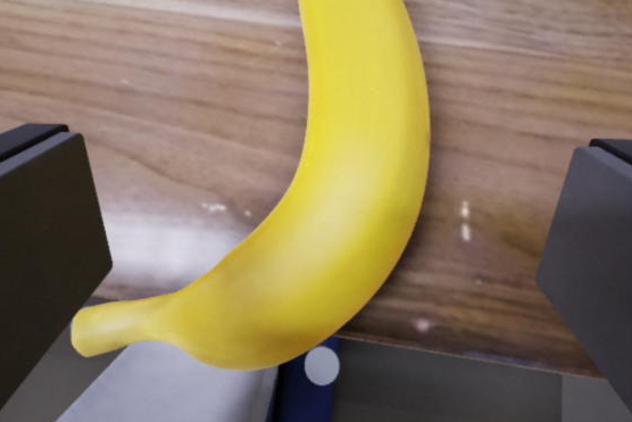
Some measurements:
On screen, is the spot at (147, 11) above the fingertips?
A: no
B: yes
B
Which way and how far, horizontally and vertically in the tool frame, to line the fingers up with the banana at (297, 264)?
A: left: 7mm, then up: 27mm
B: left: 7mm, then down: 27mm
B
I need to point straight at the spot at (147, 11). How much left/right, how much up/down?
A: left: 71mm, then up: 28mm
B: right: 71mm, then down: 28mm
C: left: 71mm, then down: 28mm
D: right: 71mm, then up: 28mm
A
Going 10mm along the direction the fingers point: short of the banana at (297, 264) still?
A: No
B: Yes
B
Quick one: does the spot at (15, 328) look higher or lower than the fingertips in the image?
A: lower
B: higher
A
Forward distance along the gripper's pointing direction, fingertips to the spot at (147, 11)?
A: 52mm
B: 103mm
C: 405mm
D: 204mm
B
